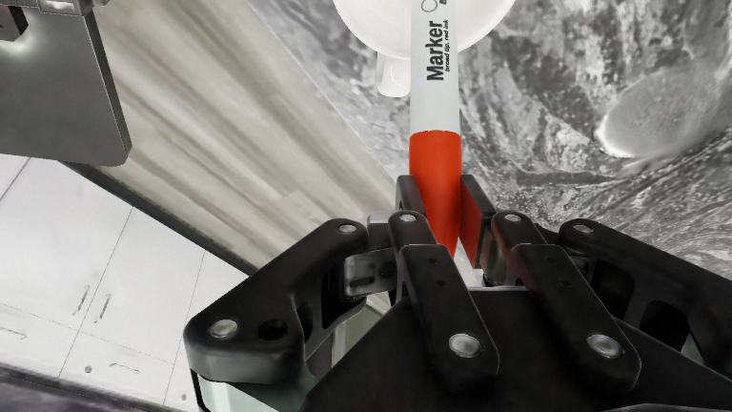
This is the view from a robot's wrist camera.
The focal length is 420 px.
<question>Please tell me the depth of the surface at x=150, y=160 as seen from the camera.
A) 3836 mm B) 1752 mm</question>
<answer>B) 1752 mm</answer>
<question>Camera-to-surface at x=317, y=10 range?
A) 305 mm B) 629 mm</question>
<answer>A) 305 mm</answer>
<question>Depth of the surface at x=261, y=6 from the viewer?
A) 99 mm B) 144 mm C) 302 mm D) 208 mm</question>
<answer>C) 302 mm</answer>
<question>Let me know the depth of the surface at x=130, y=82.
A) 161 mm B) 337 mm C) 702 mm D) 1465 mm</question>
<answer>D) 1465 mm</answer>
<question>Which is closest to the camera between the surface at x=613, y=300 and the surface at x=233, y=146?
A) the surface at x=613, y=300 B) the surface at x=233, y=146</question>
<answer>A) the surface at x=613, y=300</answer>
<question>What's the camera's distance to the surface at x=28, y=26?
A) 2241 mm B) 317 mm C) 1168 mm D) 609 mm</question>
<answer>B) 317 mm</answer>
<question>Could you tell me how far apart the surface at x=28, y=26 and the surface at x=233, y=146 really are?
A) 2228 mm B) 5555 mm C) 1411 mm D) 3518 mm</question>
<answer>C) 1411 mm</answer>
